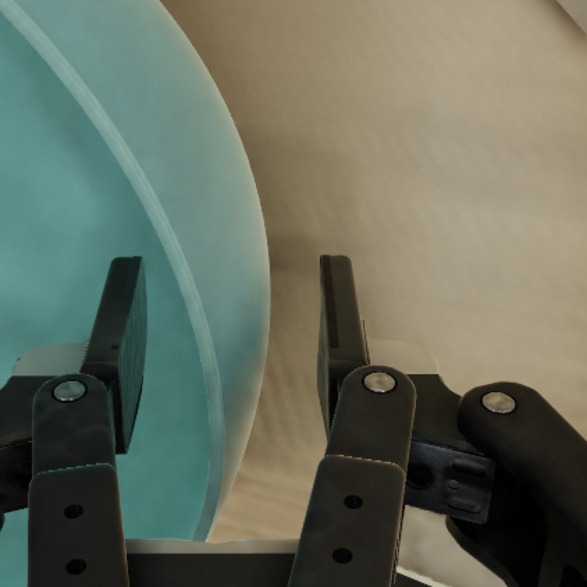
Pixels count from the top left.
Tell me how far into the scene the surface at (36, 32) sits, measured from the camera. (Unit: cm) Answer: 12.4cm.
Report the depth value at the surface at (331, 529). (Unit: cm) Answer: 11.8cm.
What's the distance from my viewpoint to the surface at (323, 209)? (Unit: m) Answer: 0.204m.
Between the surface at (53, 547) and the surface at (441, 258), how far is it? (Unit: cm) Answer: 11.1cm.
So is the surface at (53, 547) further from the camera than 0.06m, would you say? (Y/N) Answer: Y.
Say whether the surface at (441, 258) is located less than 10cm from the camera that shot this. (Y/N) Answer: N.
